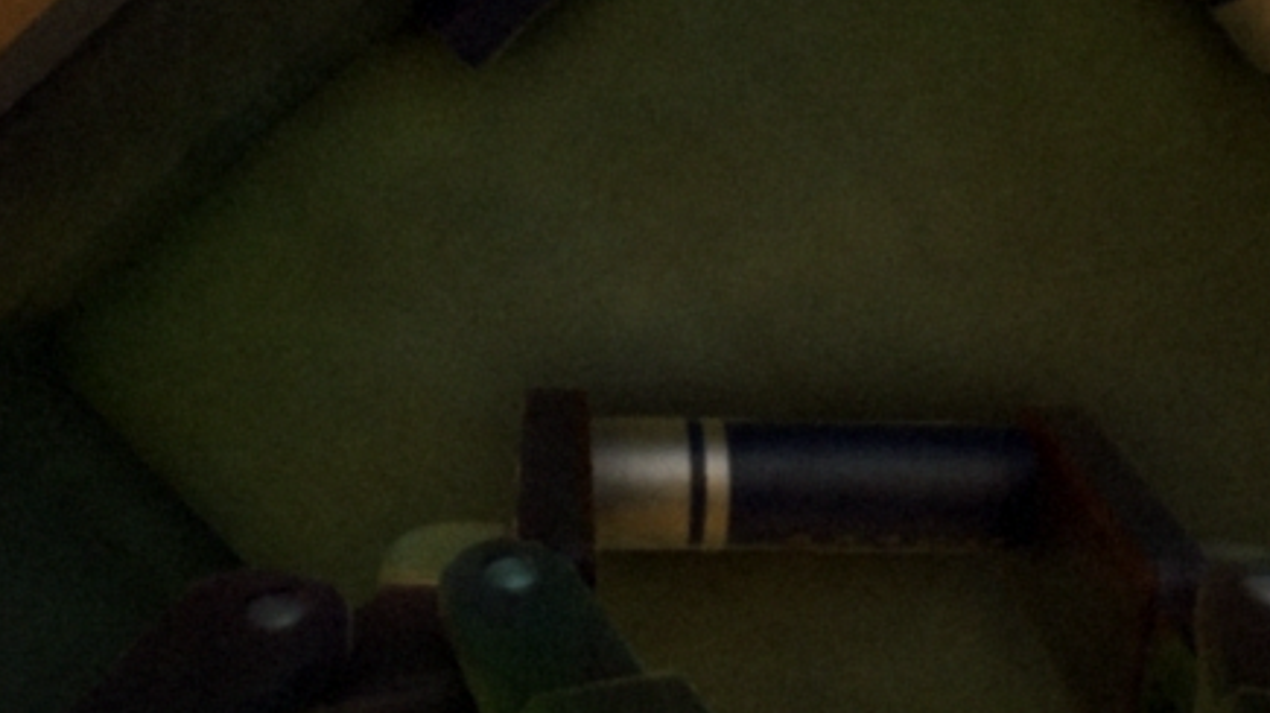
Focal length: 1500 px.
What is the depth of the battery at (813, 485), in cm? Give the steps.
Real size ≈ 1.3 cm
Edges: (813, 549), (815, 421)
Size in the image = √((815 − 813)² + (549 − 421)²) = 128 px
Distance from the camera = focal length × real size ÷ size in the image = 1500 × 1.3 ÷ 128 = 15.2 cm
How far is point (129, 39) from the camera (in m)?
0.127
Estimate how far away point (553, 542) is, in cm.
13.2
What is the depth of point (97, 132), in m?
0.140
